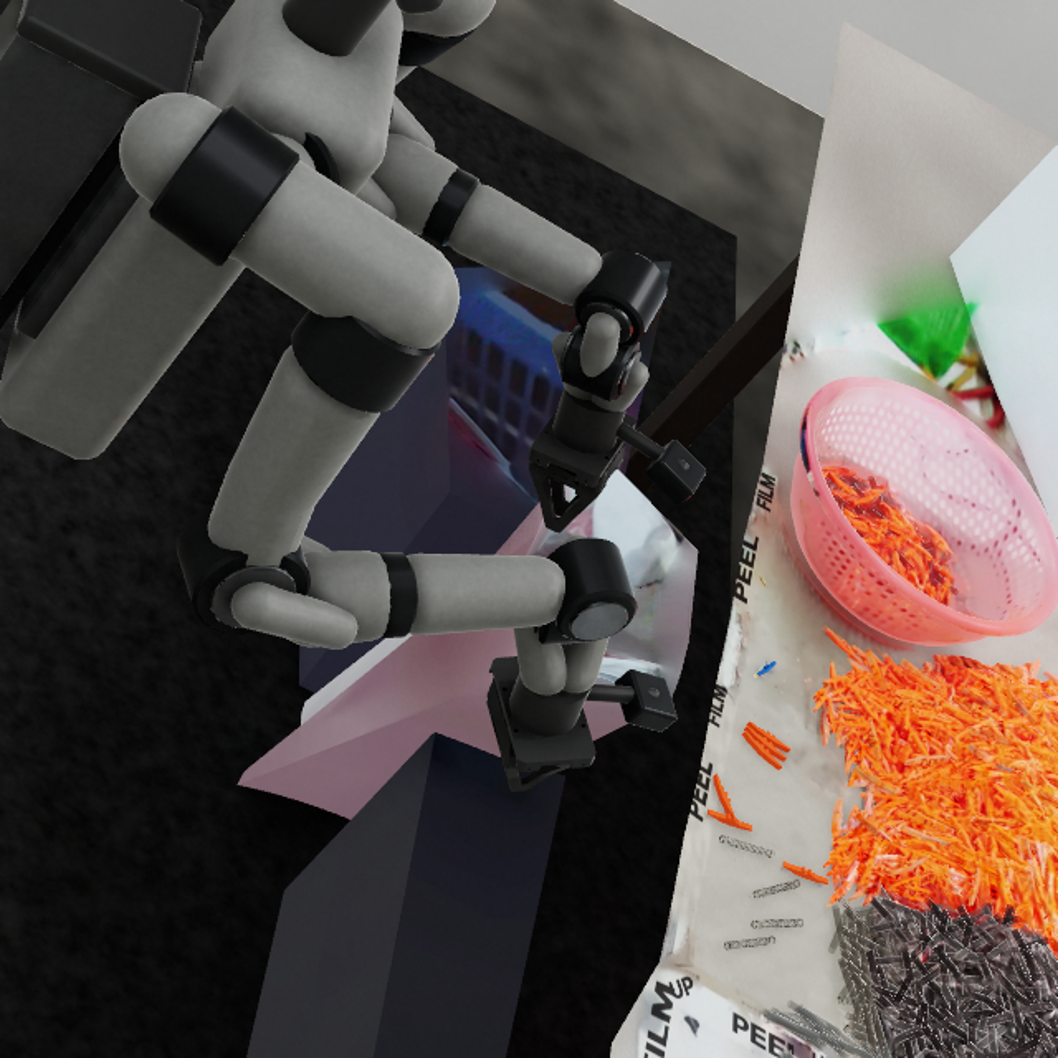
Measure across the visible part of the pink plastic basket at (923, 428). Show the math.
Real span: about 30.7 cm
Edges: (803, 409), (1027, 632)
Span in the image = sqrt((1027 - 803)^2 + (632 - 409)^2) = 316 px
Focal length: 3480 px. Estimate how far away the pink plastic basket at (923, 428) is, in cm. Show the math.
Distance from the camera = focal length * real span / span in the image = 3480 * 30.7 / 316 = 338.1 cm
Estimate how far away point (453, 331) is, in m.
3.976
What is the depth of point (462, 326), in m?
3.990
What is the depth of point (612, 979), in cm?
398.9
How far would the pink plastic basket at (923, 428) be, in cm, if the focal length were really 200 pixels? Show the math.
Distance from the camera = focal length * real span / span in the image = 200 * 30.7 / 316 = 19.4 cm
